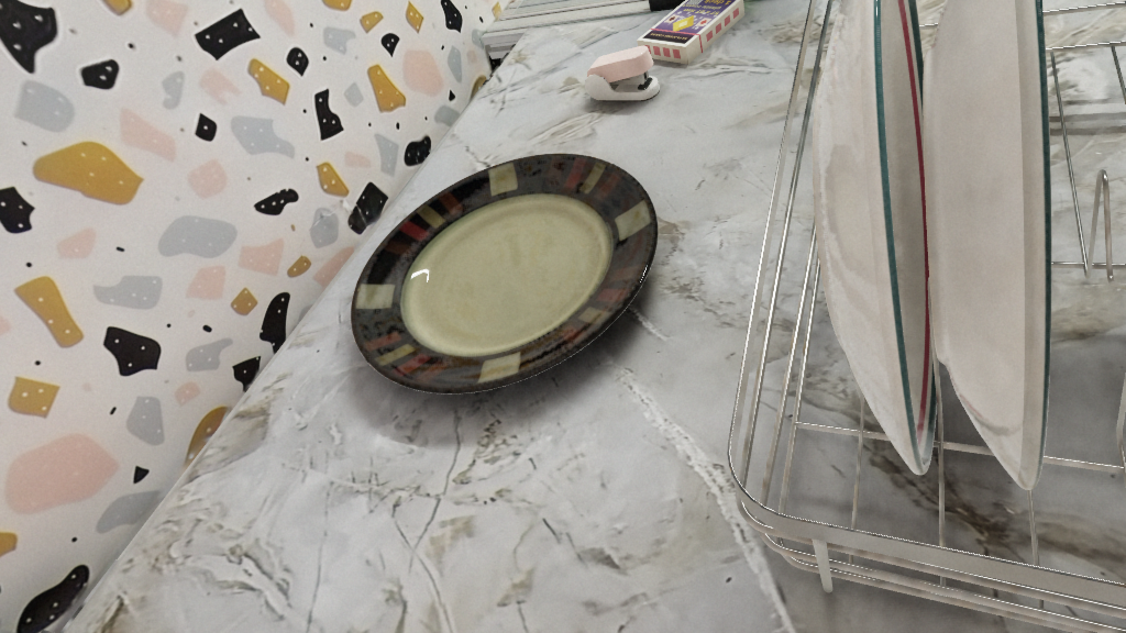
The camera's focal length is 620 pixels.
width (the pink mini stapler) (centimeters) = 6.0
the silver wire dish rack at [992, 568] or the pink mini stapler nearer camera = silver wire dish rack
